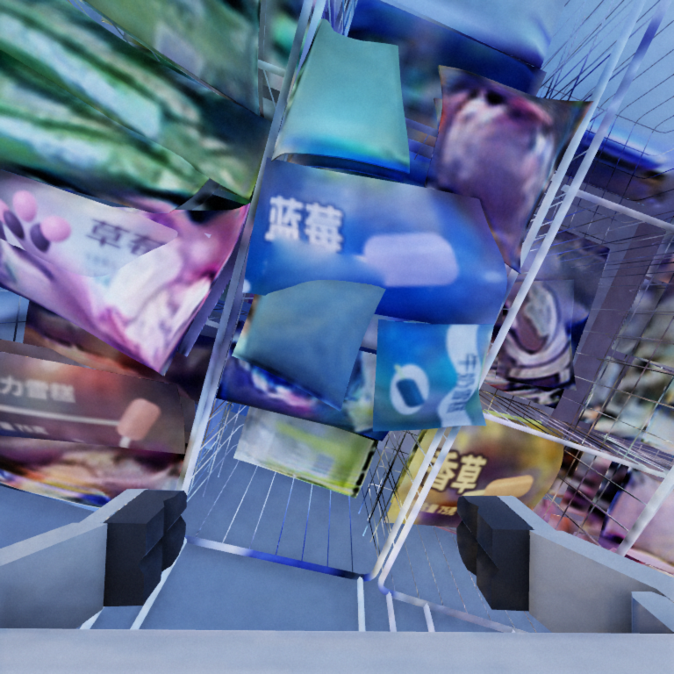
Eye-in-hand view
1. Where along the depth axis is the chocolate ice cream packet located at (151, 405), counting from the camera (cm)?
Its depth is about 22.2 centimeters.
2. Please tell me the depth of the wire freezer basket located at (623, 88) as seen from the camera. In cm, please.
17.0 centimeters, roughly.
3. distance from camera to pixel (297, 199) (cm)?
The depth is 16.0 centimeters.
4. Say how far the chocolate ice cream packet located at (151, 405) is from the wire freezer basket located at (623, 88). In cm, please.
Roughly 38.6 centimeters in a straight line.
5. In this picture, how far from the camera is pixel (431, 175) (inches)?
6.2 inches, roughly.
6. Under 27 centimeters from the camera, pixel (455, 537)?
nope
